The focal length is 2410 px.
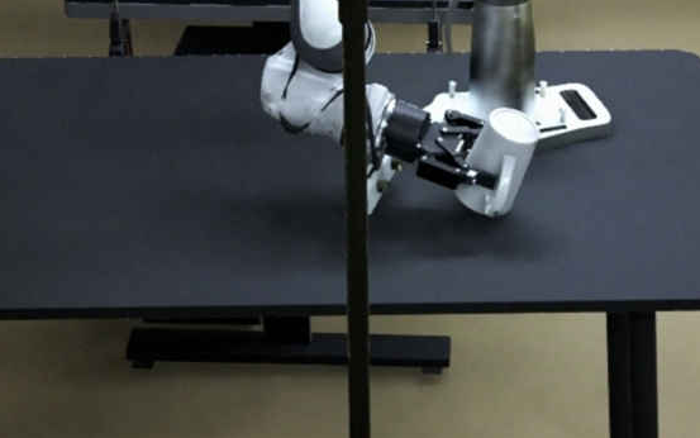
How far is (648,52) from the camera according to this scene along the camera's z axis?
366.8 centimetres

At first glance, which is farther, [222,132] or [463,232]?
[222,132]

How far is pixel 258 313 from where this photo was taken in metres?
3.101

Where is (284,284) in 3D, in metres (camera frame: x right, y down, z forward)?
(-0.085, 0.085, 3.135)

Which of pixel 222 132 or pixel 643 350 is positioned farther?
pixel 222 132

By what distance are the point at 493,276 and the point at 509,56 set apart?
375mm

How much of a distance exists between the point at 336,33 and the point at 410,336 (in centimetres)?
118.9

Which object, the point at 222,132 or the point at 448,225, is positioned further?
the point at 222,132

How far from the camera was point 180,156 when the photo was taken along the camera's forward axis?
3.426m

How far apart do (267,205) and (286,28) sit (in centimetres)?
65.9

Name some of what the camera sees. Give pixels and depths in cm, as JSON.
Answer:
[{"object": "metal mounting plate", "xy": [548, 109], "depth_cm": 347.9}, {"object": "white mug", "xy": [504, 147], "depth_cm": 316.6}, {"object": "flask", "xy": [500, 87], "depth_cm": 338.3}]

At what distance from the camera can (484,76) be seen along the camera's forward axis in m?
3.384

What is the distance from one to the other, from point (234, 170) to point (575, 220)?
49.1 centimetres

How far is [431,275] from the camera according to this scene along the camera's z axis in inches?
123.82

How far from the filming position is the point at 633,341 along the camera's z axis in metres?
3.250

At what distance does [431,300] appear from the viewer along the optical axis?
121.80 inches

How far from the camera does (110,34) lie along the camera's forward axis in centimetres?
373.3

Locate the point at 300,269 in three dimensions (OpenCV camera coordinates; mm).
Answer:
(-65, 66, 3165)
